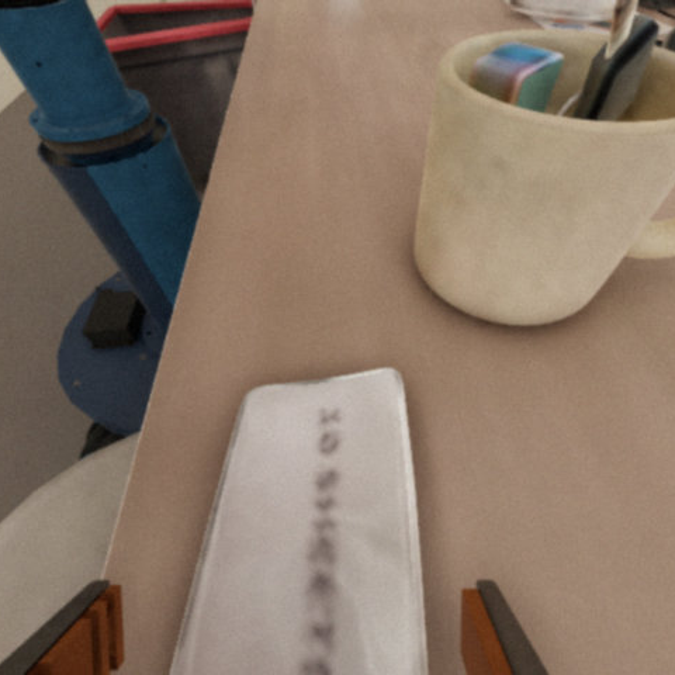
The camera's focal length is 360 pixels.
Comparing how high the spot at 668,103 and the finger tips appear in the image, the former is higher.
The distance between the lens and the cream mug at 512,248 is 13.0 centimetres.
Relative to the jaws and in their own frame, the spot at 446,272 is 5.1 centimetres to the right, 8.1 centimetres up and 9.0 centimetres forward.
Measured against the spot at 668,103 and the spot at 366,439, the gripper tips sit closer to the spot at 366,439.
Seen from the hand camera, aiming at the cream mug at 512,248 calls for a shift up.
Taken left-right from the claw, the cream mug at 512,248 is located 6.8 centimetres to the right.
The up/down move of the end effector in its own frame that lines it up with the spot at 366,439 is 2.3 centimetres up.
